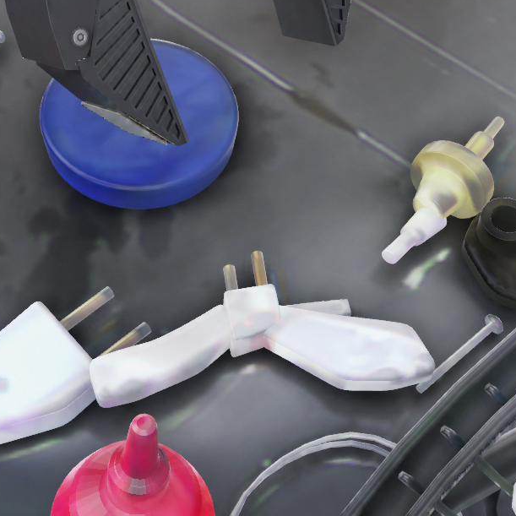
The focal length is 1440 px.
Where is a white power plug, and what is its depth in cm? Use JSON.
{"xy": [32, 353], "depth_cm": 44.1}
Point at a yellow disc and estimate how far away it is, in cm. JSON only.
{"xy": [441, 195], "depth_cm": 48.2}
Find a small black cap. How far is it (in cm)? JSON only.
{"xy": [510, 279], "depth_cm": 47.6}
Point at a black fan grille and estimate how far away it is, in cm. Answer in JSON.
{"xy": [420, 475], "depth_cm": 33.7}
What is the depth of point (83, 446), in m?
0.440
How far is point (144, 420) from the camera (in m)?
0.305
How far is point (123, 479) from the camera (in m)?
0.318
